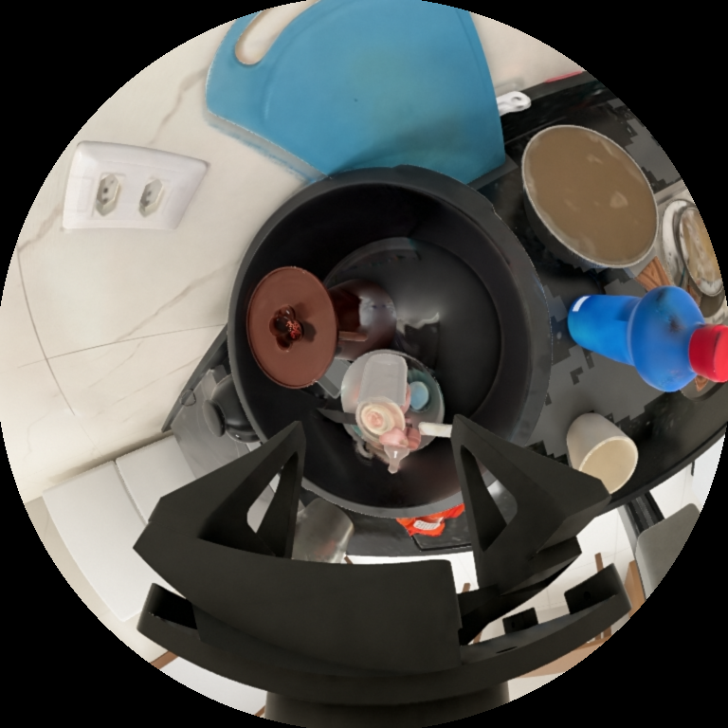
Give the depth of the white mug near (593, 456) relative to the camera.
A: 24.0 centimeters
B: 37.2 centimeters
A: 24.0 centimeters
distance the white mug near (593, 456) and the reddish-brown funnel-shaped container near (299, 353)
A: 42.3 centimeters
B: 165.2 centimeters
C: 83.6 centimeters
A: 42.3 centimeters
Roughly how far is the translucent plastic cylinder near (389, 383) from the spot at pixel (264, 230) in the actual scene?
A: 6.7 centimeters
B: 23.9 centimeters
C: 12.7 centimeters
B: 23.9 centimeters
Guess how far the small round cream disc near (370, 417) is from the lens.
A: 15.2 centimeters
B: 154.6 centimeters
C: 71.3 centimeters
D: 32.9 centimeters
D: 32.9 centimeters
